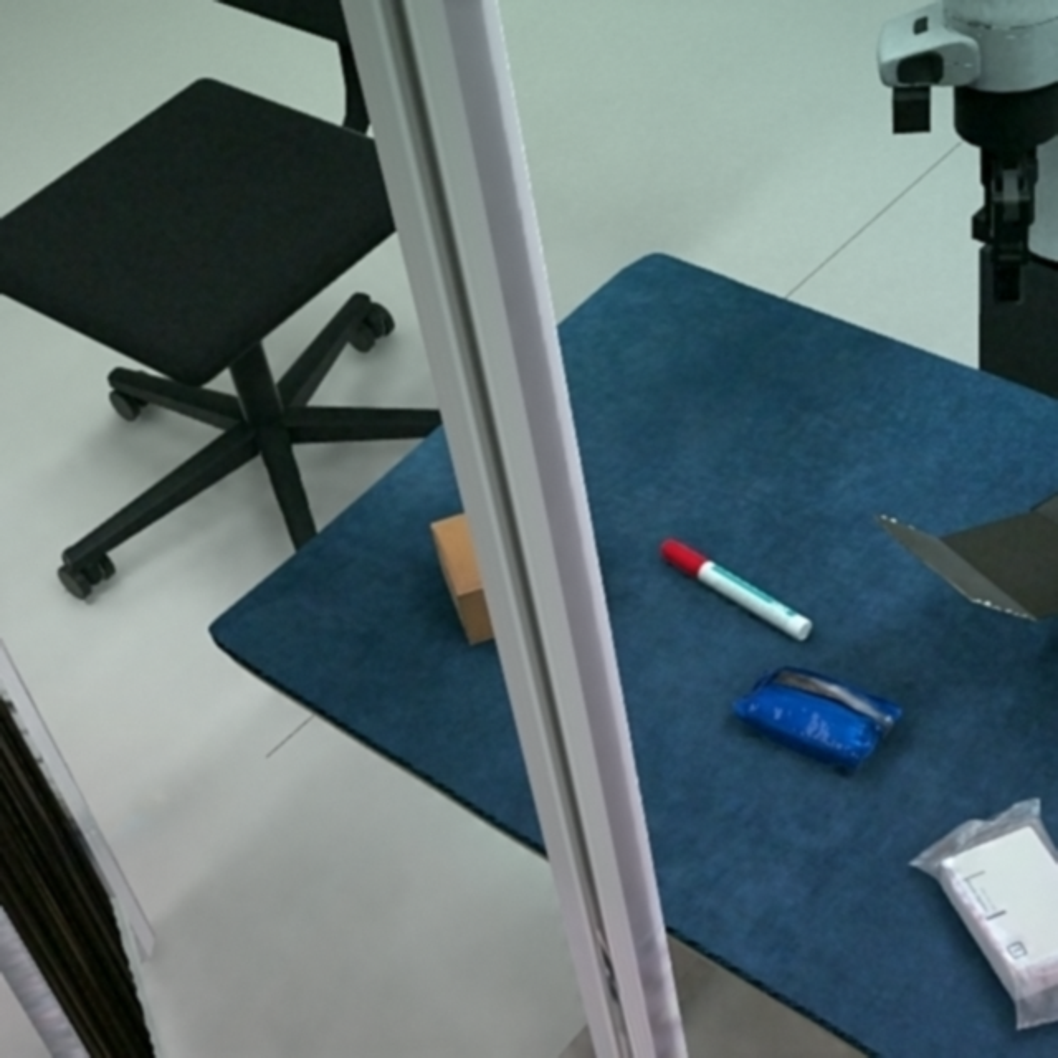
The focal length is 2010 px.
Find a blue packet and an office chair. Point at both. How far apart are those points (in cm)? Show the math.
Blue packet: pixel (847, 734), depth ≈ 146.2 cm
Office chair: pixel (171, 248), depth ≈ 247.6 cm
Difference in the image plane ≈ 83.3 cm
Depth difference = 247.6 − 146.2 = 101.4 cm
Distance = √(difference in the image plane² + depth difference²) = √(83.3² + 101.4²) = 131.2 cm
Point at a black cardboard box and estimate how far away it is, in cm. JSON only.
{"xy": [1015, 582], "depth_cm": 142.5}
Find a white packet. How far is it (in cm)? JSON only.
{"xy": [999, 855], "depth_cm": 136.2}
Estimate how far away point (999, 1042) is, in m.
1.302
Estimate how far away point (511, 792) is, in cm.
150.7
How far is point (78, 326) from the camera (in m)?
2.438
